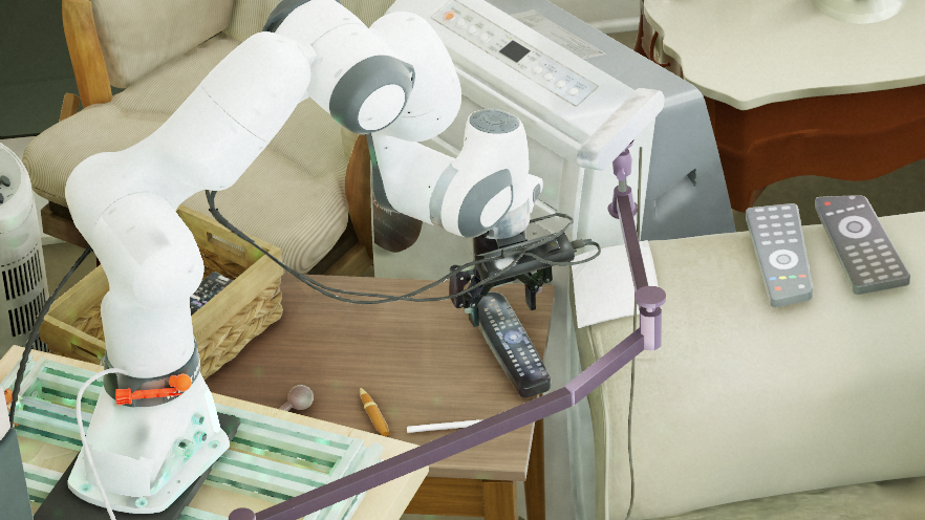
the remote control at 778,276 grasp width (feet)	0.2
